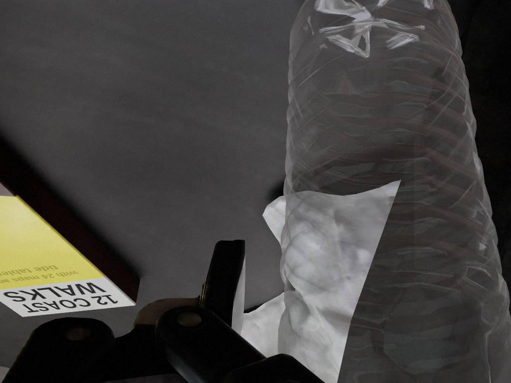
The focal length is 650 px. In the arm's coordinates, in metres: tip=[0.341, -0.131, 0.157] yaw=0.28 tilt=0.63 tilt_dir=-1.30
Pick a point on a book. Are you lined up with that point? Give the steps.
Book: at (49, 240)
Spot straight below the gripper: above the image
Offset right in the image ≈ -0.159 m
Offset up in the image ≈ -0.171 m
Image right, in the arm's axes = (cos(yaw), sin(yaw)) = (cos(0.28), sin(0.28)) = (0.961, 0.276)
Image up, in the arm's axes = (-sin(yaw), cos(yaw)) = (-0.276, 0.961)
Move = offset right × image right + offset up × image up = -0.159 × (0.961, 0.276) + (-0.171) × (-0.276, 0.961) = (-0.106, -0.208) m
New position = tip + move = (0.341, -0.131) + (-0.106, -0.208) = (0.235, -0.339) m
Length of the move = √((-0.106)² + (-0.208)²) = 0.233 m
Lined up (within 0.02 m)? 0.233 ≥ 0.02, so no
